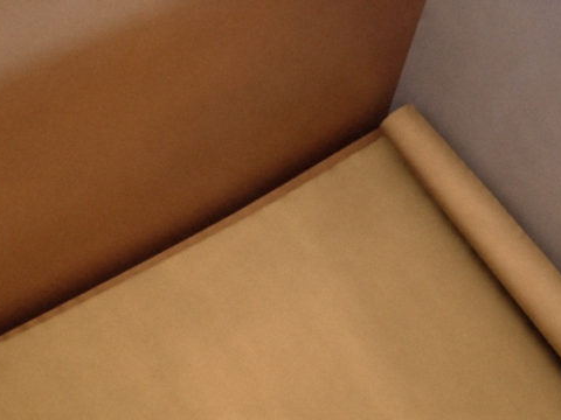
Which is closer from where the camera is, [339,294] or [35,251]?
[35,251]

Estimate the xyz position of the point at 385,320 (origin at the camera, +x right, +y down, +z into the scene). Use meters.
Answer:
(0.016, 0.017, 0.352)

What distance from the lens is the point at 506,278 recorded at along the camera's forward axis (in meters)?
0.353

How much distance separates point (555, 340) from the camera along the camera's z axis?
0.348 meters

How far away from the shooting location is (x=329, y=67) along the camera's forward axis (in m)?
0.347

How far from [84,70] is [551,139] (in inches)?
2.96

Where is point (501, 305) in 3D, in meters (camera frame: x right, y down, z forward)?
(0.034, 0.015, 0.356)

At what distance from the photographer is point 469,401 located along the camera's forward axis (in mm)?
348

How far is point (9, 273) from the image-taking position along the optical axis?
0.332m

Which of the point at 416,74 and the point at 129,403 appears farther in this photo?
the point at 416,74

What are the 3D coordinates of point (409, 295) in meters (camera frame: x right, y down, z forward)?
(0.020, 0.013, 0.355)

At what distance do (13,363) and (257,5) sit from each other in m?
0.064

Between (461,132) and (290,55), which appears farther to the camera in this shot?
(461,132)

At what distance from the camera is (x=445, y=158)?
36.1cm

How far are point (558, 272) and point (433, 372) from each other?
24mm

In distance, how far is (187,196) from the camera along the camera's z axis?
34.9 cm

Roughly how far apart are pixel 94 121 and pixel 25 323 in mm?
42

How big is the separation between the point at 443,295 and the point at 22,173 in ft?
0.247

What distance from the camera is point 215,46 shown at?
0.320m

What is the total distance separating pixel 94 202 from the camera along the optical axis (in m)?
0.332

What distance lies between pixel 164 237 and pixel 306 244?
0.072 ft
